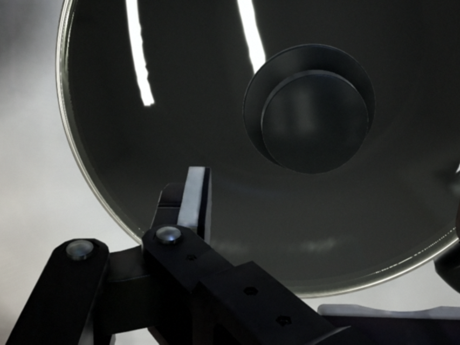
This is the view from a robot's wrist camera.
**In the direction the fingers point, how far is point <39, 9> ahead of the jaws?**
about 0.216 m

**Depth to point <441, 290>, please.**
about 0.453 m

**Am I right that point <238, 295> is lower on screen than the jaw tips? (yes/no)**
yes

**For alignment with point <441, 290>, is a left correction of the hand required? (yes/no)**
no

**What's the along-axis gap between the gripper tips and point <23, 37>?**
about 0.216 m

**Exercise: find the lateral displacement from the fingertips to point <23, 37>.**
left: 0.175 m

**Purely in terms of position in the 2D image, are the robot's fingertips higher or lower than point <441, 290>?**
higher

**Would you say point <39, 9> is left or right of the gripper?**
left

